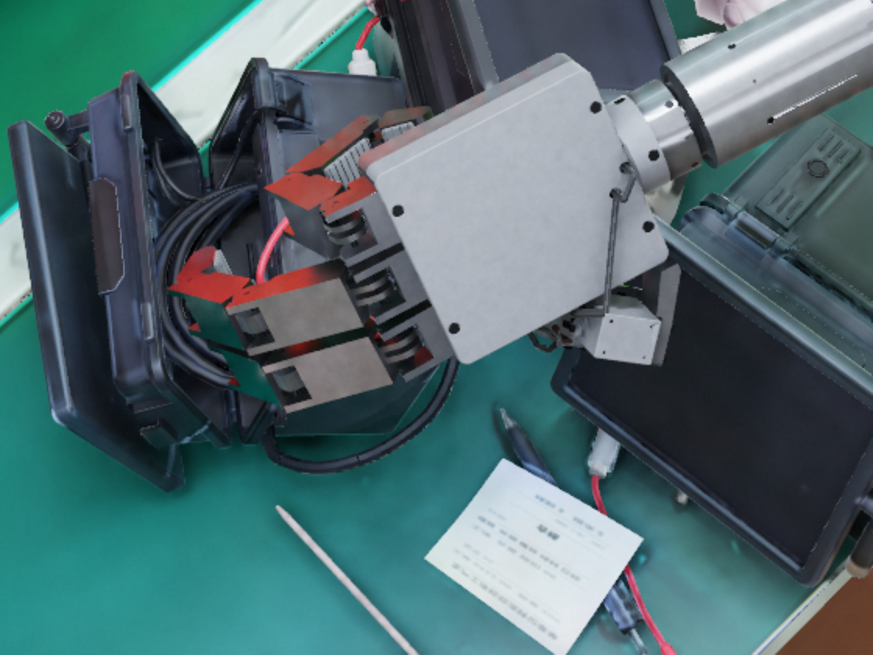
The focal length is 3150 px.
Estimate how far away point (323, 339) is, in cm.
135.1
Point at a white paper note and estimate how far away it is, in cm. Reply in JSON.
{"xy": [551, 531], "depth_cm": 153.8}
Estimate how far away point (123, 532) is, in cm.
155.8
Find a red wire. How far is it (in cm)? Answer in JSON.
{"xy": [600, 453], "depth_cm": 155.5}
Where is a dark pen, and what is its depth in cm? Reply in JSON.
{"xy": [619, 601], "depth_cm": 151.8}
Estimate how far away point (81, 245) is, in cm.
154.7
